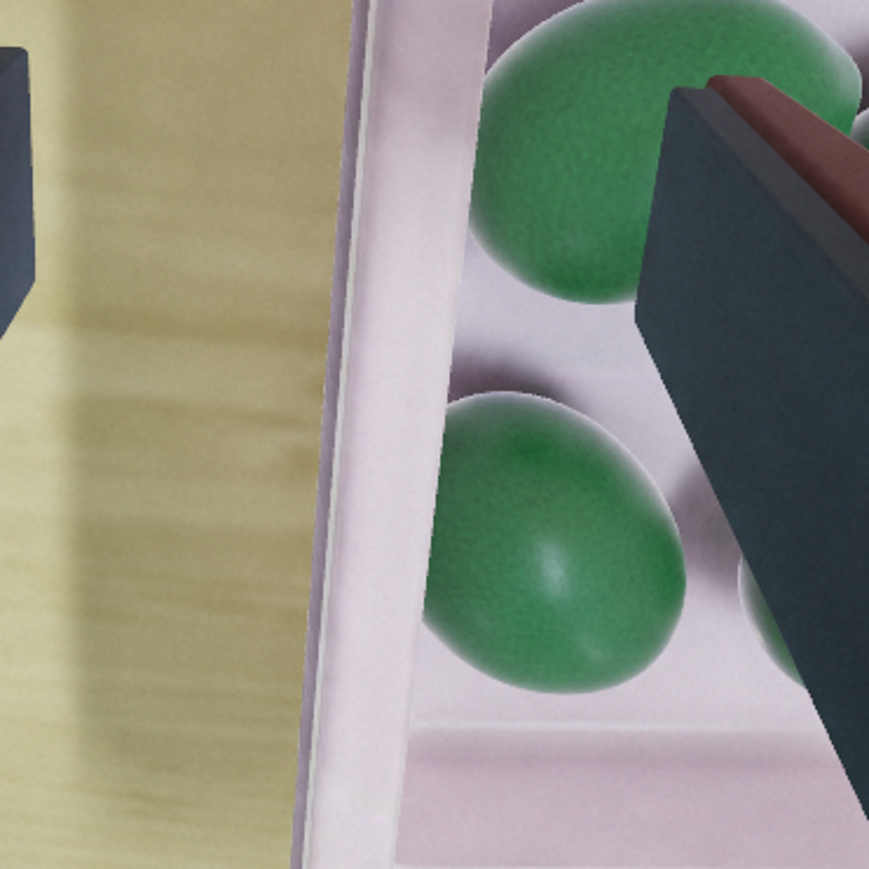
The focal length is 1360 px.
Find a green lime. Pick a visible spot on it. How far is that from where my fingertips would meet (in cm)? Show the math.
Where the fingertips would meet: pixel (341, 178), depth ~ 10.9 cm
Green lime: pixel (565, 497), depth ~ 25.8 cm
Forward = object depth - fingertip depth = 25.8 - 10.9 = 14.9 cm
Right of the fingertips ~ 4.7 cm
Down from the fingertips ~ 4.3 cm
Straight-line distance = sqrt(forward**2 + right**2 + down**2) = sqrt(14.9**2 + 4.7**2 + 4.3**2) = 16.2 cm
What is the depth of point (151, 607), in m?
0.325
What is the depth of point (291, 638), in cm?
33.0
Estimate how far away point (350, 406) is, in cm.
14.6
